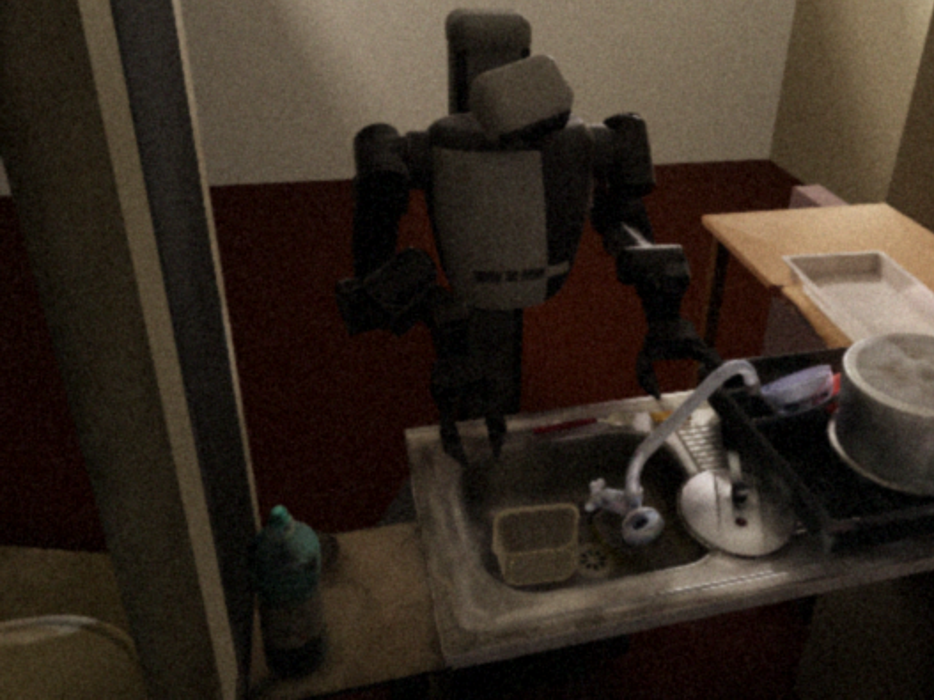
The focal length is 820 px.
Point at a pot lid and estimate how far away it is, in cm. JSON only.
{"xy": [741, 525], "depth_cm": 132.6}
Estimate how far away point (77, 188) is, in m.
0.849
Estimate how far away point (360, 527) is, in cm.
240.8
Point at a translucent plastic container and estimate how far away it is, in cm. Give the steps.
Pixel: (539, 530)
Opposite edges: (536, 507), (536, 582)
Apparent size = 582 - 507 = 75 px
Actual size ~ 13.1 cm
Distance = focal length * actual size / apparent size = 820 * 13.1 / 75 = 143.2 cm
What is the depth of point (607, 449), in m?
1.565
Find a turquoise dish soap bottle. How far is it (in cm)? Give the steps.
Pixel: (282, 599)
Opposite edges: (259, 604), (322, 598)
Apparent size = sqrt((322 - 259)**2 + (604 - 598)**2) = 63 px
Actual size ~ 7.5 cm
Distance = focal length * actual size / apparent size = 820 * 7.5 / 63 = 97.6 cm
